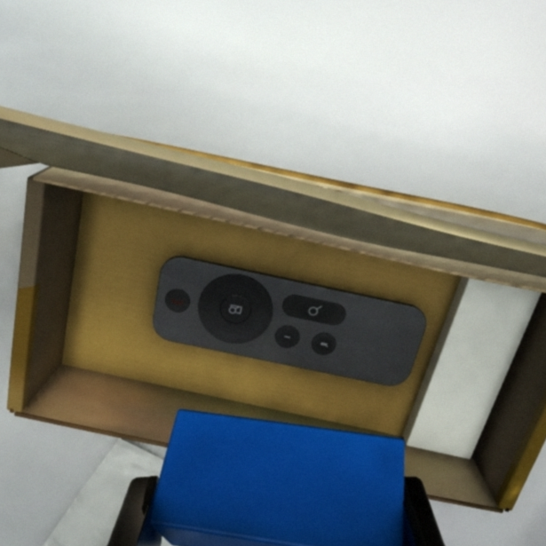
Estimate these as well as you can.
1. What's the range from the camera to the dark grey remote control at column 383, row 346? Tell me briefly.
The dark grey remote control at column 383, row 346 sits about 0.285 meters away.
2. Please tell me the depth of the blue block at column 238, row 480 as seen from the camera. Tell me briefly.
Somewhere near 0.130 meters.
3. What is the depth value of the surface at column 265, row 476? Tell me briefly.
Estimated at 0.130 meters.
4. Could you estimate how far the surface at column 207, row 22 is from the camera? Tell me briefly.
Roughly 0.246 meters from the viewpoint.
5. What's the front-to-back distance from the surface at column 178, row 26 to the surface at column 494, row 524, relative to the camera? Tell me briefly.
Something like 0.086 meters.
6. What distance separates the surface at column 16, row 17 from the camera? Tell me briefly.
Its depth is about 0.247 meters.
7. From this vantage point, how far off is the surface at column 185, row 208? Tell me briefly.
The depth is 0.230 meters.
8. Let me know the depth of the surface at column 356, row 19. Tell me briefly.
0.244 meters.
